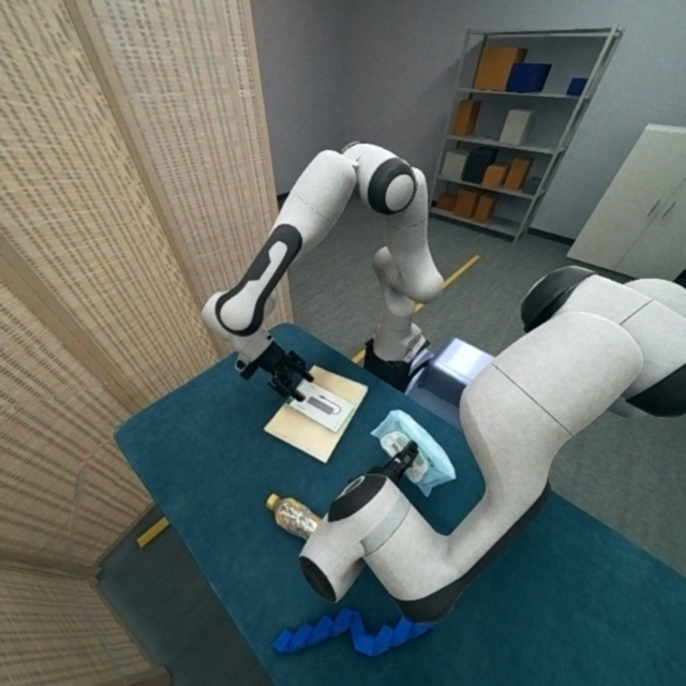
Tell me the distance from the camera to the notepad seen at x=310, y=437.
Answer:
84.0 cm
is the camera less than 20 cm away from point x=282, y=622
(yes/no)
Answer:
No
Point x=70, y=549 or the plastic drink bottle seen at x=296, y=522: which one is nearer the camera?
Answer:
The plastic drink bottle seen at x=296, y=522
Judging from the image, how far is the blue snake puzzle seen at x=298, y=639 from the notepad seen at x=310, y=437?
Answer:
41.4 cm
Could you tell me how far apart point x=218, y=63 and point x=180, y=60 really are?
Answer:
12.3 cm
How far into the scene is the blue snake puzzle seen at x=298, y=639, counting from the camera?
Answer:
53.2 cm
Not the pixel distance, the real one: how far is the plastic drink bottle seen at x=296, y=522 from point x=419, y=240?
Answer:
74.4 cm
i need the depth for point x=180, y=60
Answer:
88.3 cm
